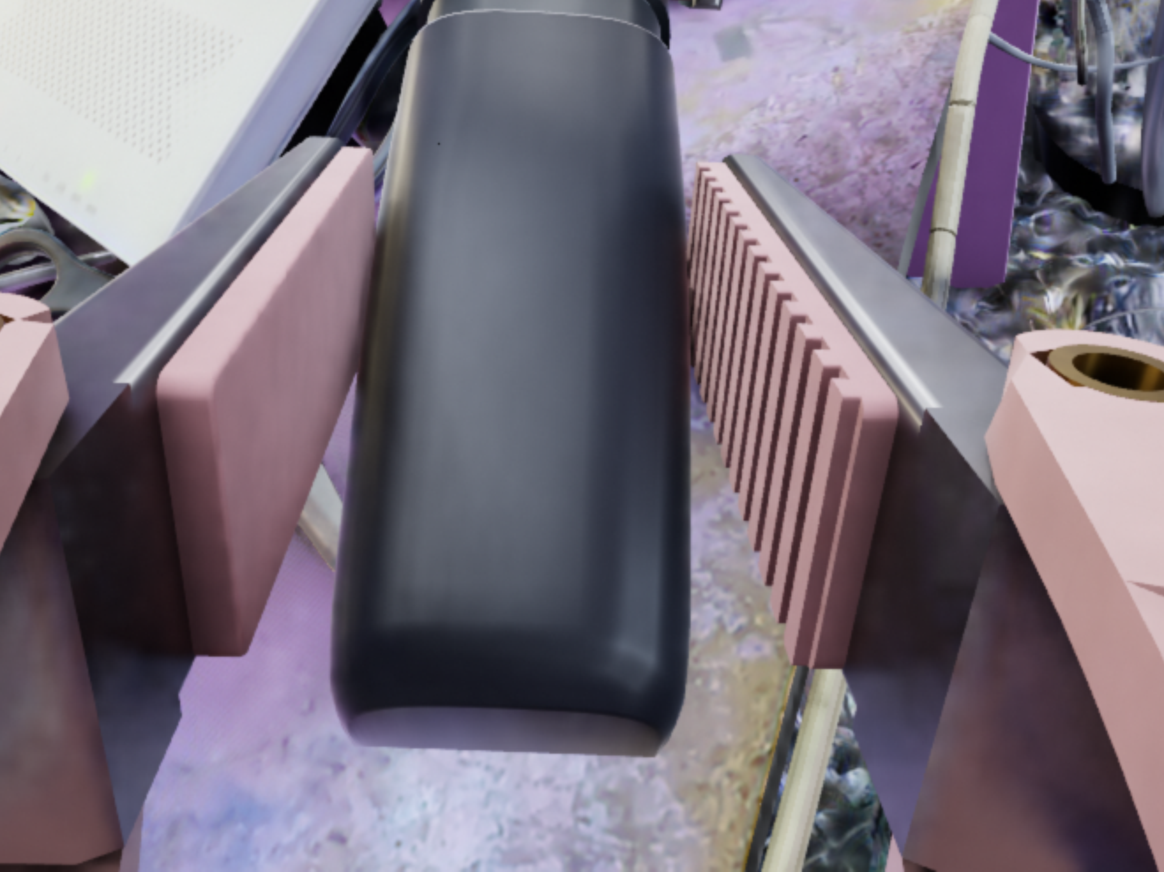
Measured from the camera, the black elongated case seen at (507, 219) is 3.9 inches away.
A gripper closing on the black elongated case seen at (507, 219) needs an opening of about 1.3 inches.
